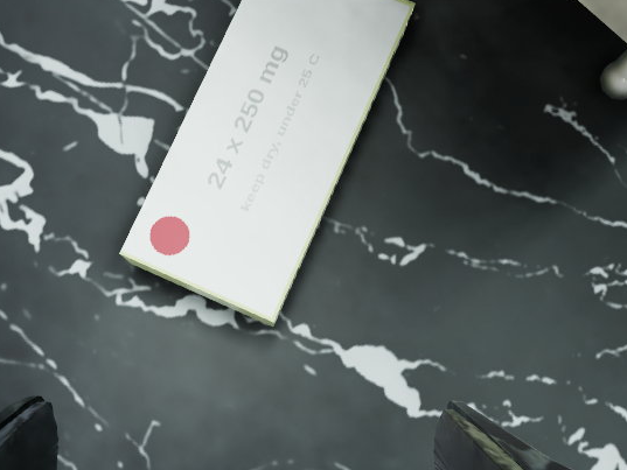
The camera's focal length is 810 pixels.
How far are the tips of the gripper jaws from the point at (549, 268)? roughly 14.3 cm
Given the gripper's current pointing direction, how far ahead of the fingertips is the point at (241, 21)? Roughly 13.6 cm.
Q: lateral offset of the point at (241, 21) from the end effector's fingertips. 0.2 cm left to line up with the point at (241, 21).
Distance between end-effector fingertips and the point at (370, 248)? Around 11.8 cm, I'd say.
